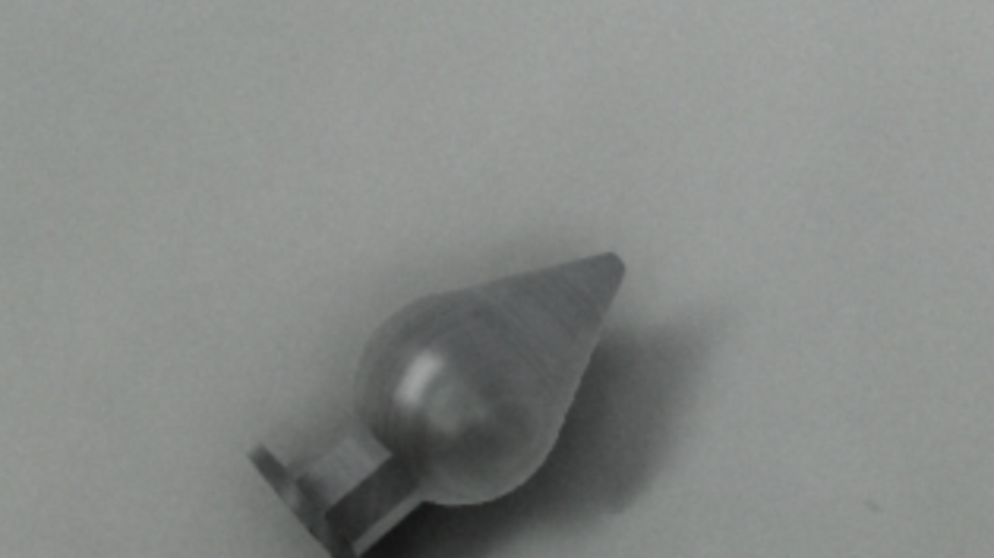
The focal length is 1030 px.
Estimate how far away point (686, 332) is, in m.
0.18
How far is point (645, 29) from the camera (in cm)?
21.3
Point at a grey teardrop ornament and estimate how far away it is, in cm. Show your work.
Pixel: (443, 424)
Endpoints: (393, 312), (533, 475)
Span in pixels = sqrt((533 - 393)^2 + (475 - 312)^2) = 215 px
Actual span: about 3.1 cm
Depth = focal length * actual span / span in pixels = 1030 * 3.1 / 215 = 14.9 cm
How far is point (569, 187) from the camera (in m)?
0.20
